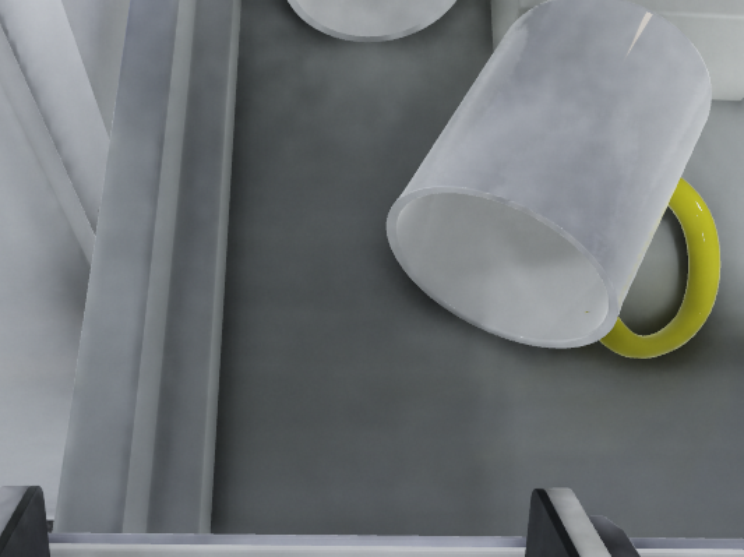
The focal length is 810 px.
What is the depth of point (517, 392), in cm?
29.7
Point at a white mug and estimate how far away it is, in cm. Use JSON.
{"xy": [559, 162], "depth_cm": 24.5}
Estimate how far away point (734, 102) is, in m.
0.359
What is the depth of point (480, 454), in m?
0.286
